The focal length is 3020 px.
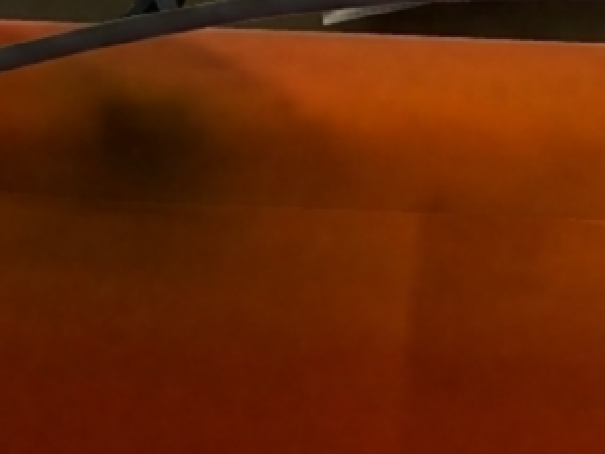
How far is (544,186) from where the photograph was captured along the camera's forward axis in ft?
1.76

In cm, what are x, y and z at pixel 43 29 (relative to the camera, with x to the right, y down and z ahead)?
(-4.9, -3.7, 57.0)

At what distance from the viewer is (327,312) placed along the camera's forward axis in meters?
0.54

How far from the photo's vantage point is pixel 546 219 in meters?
0.54

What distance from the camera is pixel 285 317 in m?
0.54

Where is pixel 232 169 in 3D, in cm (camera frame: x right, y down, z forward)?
(-1.2, -1.0, 54.2)

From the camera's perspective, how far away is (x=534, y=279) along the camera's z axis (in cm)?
53.7

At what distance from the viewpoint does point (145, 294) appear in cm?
54.5

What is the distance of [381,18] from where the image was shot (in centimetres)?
100.7

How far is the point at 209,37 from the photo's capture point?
22.27 inches

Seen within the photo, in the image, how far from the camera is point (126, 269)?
1.783ft

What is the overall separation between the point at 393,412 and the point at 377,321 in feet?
0.07

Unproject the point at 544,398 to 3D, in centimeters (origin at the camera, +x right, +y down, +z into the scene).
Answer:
(4.4, 3.1, 55.1)

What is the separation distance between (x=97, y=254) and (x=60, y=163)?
1.8 cm
